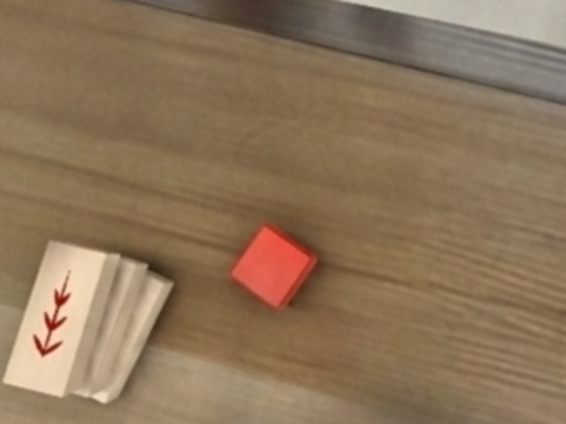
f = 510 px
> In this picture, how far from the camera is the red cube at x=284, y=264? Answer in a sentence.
The distance from the camera to the red cube at x=284, y=264 comes out to 9.5 inches.
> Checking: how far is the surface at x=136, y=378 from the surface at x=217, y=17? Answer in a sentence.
The direct distance between the surface at x=136, y=378 and the surface at x=217, y=17 works out to 7.7 inches.
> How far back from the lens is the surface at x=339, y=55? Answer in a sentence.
The surface at x=339, y=55 has a depth from the camera of 10.9 inches.
